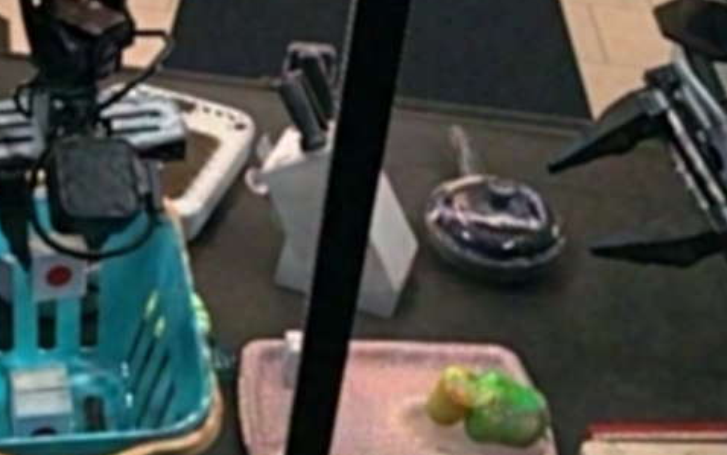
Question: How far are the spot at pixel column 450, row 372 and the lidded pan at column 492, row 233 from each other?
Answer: The estimated distance from the lidded pan at column 492, row 233 to the spot at pixel column 450, row 372 is 0.193 m.

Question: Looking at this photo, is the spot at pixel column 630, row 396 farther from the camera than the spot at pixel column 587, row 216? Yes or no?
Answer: no

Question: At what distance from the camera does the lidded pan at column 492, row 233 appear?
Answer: The distance from the camera to the lidded pan at column 492, row 233 is 1.127 m.

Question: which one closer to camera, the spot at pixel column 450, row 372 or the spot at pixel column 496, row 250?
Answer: In this photo, of the spot at pixel column 450, row 372 and the spot at pixel column 496, row 250, the one closer to the camera is the spot at pixel column 450, row 372.

